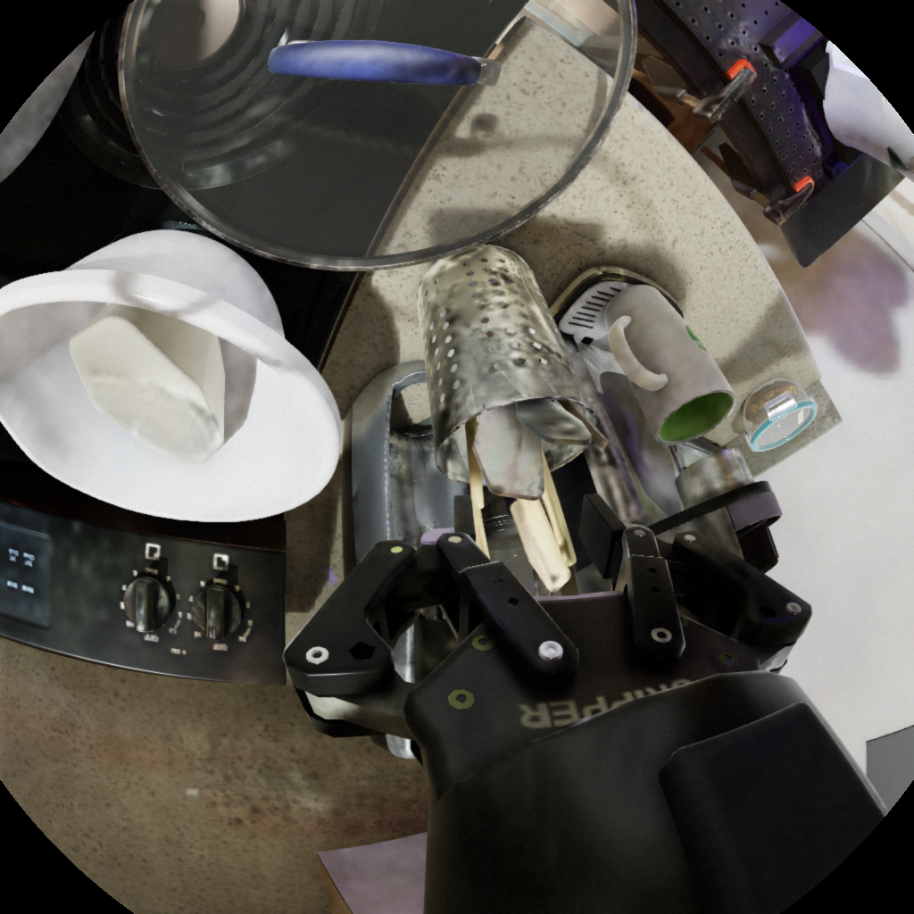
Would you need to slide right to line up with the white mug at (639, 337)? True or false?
True.
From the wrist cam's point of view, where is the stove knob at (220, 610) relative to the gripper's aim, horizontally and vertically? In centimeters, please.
left 24.2, down 13.9
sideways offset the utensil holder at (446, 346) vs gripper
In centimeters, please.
left 3.8
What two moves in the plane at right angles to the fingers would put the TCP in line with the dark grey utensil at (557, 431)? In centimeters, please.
right 2.1, up 3.0
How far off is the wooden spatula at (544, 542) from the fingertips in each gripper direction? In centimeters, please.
right 4.3, down 8.5, forward 11.7
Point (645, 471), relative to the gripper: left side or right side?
right
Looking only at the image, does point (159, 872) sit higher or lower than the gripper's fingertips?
Lower.
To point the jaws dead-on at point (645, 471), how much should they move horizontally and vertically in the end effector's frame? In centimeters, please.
right 14.7, down 3.8
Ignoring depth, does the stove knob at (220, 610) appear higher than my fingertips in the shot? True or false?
False.
